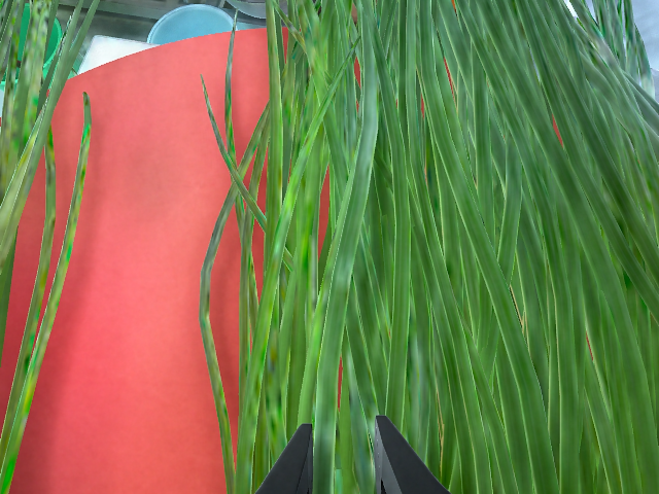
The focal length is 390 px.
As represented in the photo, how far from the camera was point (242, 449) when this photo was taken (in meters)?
0.11

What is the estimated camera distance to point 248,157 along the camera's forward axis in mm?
162

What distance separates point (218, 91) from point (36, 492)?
0.583 ft

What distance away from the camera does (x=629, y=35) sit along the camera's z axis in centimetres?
17.0

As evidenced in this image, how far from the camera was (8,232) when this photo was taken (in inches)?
5.61

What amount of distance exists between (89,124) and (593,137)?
0.20 meters

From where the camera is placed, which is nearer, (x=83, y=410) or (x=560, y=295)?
(x=560, y=295)

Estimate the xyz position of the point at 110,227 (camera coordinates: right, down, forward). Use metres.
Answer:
(-0.095, -0.008, 0.167)

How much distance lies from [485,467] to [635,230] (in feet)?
0.27

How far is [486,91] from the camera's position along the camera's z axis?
0.15 metres

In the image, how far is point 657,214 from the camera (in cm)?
12.4

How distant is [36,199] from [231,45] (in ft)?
0.37

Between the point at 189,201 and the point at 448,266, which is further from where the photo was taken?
the point at 189,201

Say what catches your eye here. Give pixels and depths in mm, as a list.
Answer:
- green onion handful [311,67]: 158 mm

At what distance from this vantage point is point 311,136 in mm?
141

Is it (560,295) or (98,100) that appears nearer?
(560,295)

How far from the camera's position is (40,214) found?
6.66 inches

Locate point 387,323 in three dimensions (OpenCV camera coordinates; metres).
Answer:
(0.020, 0.026, 0.131)
